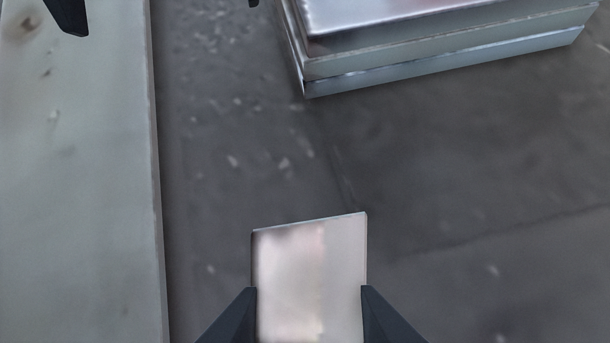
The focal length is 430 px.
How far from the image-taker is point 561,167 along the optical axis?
212 mm

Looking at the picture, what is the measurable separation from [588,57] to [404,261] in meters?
0.159

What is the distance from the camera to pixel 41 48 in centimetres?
21.8

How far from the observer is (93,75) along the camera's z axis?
0.689 ft

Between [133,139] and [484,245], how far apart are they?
0.168m

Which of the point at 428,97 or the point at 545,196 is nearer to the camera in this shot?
the point at 545,196

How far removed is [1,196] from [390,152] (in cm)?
17.8

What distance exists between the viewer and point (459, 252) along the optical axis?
197mm

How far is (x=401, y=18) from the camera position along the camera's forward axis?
19.4 cm

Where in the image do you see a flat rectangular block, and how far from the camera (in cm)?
[404,73], 22.8 cm

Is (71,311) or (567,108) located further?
(567,108)

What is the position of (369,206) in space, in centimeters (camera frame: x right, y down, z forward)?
(3.1, 1.7, 20.7)

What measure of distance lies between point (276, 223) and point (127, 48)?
116 millimetres

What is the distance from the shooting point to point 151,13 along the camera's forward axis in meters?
0.259

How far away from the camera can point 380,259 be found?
196 mm

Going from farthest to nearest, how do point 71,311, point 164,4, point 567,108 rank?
1. point 164,4
2. point 567,108
3. point 71,311

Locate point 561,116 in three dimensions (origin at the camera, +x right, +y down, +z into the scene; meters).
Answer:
(0.133, -0.029, 0.224)

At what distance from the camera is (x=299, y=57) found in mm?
209
